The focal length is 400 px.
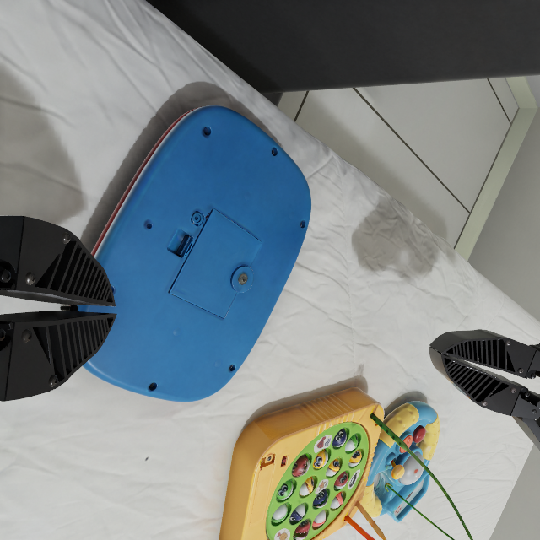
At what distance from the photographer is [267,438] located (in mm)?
332

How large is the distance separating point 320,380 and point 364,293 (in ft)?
0.321

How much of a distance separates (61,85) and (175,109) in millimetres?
63

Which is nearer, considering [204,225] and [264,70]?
[204,225]

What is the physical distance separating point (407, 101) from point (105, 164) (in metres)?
1.362

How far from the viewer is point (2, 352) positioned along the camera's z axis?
11.1cm

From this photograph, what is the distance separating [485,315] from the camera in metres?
0.618

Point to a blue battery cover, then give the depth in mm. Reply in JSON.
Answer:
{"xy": [226, 241], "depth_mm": 248}

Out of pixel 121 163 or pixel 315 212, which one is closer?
pixel 121 163

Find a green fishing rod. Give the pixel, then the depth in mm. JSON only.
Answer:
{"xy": [377, 420], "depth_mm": 401}

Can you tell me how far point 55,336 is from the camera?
13.6 cm

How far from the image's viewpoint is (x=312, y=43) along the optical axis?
1.162ft

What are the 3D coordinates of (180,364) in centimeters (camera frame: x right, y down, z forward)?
(-5.4, 5.7, 24.6)

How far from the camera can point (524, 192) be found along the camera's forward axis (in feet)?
5.640

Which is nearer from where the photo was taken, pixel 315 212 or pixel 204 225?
pixel 204 225

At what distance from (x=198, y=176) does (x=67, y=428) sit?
174 mm

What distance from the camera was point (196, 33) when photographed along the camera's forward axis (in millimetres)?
429

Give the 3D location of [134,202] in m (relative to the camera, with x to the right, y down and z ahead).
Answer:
(-0.070, -0.035, 0.209)

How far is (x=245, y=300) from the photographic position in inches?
10.57
